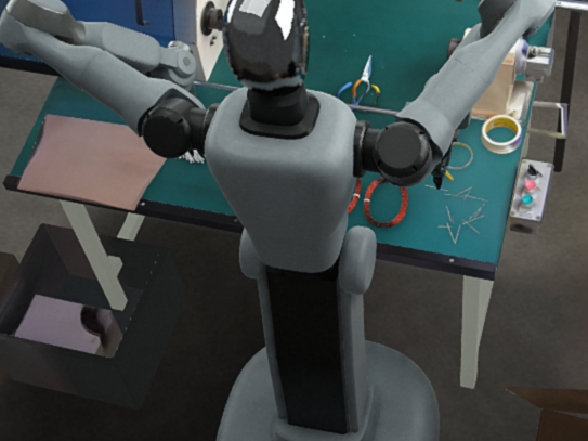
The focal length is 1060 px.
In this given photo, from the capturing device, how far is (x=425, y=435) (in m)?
2.673

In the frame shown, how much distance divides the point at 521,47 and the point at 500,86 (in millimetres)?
111

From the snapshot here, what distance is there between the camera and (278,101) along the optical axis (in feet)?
5.942

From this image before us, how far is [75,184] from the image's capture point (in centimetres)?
266.4

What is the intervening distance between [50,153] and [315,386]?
918mm

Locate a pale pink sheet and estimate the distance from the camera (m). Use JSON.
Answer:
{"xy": [125, 168], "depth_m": 2.677}

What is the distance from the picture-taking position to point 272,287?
2259mm

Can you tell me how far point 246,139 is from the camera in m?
1.854

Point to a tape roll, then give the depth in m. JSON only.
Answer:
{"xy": [508, 121], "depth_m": 2.600}

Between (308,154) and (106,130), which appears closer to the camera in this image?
(308,154)

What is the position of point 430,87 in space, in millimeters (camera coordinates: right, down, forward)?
(244, -238, 1888)

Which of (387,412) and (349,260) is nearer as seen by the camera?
(349,260)

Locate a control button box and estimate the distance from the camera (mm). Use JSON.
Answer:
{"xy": [521, 221], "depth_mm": 2446}

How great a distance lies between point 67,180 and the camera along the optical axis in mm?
2676

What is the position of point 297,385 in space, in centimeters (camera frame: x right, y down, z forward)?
(0.8, 38.6, 248.7)

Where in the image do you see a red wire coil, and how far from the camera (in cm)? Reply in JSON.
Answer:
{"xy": [401, 212], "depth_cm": 249.1}

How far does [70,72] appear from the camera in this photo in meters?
1.982

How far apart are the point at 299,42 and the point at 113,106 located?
460 millimetres

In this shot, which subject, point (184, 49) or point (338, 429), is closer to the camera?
point (184, 49)

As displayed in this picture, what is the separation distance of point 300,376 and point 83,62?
0.909 m

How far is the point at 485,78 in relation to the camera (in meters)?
1.877
